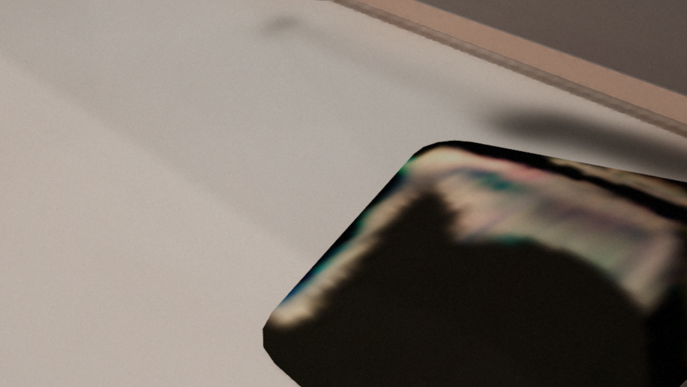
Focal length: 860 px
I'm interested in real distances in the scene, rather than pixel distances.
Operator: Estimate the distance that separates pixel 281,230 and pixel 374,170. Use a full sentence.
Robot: Between pixel 281,230 and pixel 374,170, the distance is 2.1 in.
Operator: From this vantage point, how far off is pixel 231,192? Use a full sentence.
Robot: From where the picture was taken, pixel 231,192 is about 13.2 in away.
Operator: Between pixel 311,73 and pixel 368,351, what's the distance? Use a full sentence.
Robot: Measured point to point, pixel 311,73 and pixel 368,351 are 7.6 in apart.
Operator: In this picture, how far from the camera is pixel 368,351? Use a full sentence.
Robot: Looking through the camera, pixel 368,351 is about 10.2 in away.
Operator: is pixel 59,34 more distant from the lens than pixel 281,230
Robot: yes
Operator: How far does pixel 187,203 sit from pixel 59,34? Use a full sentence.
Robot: The distance separating pixel 59,34 and pixel 187,203 is roughly 7.3 in.
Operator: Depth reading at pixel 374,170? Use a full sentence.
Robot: The photo places pixel 374,170 at a depth of 13.6 in.
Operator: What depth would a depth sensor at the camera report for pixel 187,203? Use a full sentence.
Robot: Pixel 187,203 has a depth from the camera of 13.0 in.
